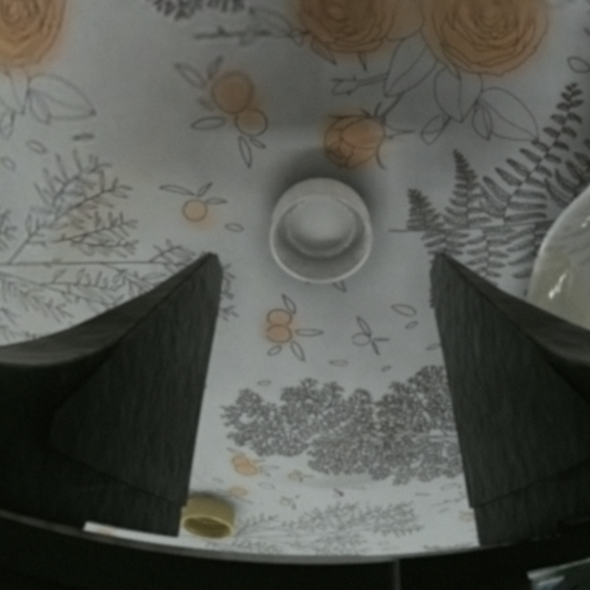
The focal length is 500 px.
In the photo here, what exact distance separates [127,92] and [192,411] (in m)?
0.097

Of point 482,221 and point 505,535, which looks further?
point 482,221

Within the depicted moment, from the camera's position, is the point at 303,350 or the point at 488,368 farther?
the point at 303,350

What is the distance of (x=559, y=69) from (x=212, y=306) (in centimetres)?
12.8

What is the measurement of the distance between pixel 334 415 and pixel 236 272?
8.5 cm

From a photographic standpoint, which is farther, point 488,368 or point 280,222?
point 280,222

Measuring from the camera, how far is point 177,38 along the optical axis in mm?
131

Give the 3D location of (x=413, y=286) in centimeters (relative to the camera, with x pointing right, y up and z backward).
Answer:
(4.3, 0.3, -17.9)

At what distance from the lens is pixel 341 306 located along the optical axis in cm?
18.6

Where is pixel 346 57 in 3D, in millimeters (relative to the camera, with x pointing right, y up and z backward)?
(14, 68, -133)

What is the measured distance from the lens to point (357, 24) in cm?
12.7

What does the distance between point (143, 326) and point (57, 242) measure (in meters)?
0.110

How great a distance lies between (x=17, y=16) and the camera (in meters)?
0.127

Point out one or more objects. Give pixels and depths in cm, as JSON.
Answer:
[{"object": "yellow bottle cap", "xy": [197, 520], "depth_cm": 28.3}, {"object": "white bottle cap", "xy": [333, 249], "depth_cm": 16.7}]

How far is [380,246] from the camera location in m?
0.170

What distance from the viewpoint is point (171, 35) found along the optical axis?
0.131 metres

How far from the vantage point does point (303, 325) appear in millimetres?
192

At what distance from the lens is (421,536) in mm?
296
